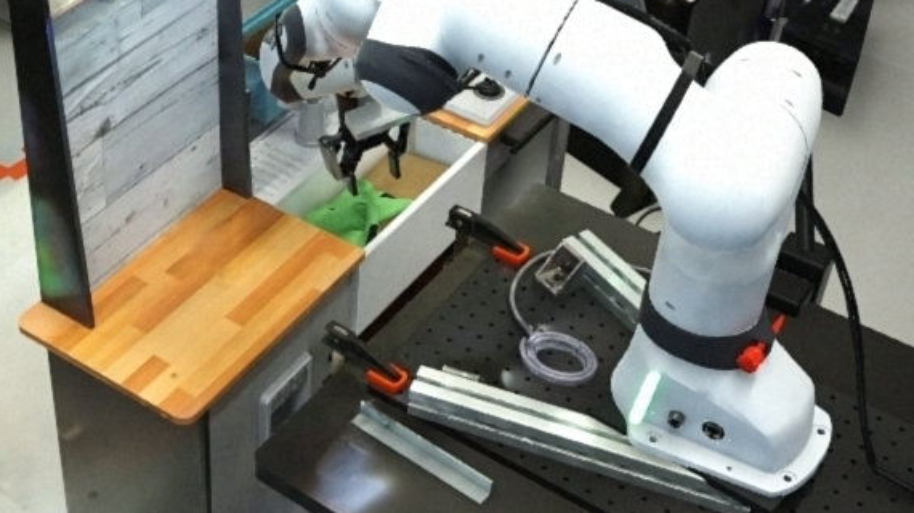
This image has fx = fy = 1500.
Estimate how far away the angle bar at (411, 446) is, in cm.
164.7
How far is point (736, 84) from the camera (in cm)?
135.6
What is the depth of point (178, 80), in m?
1.987
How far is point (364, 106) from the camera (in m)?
1.961
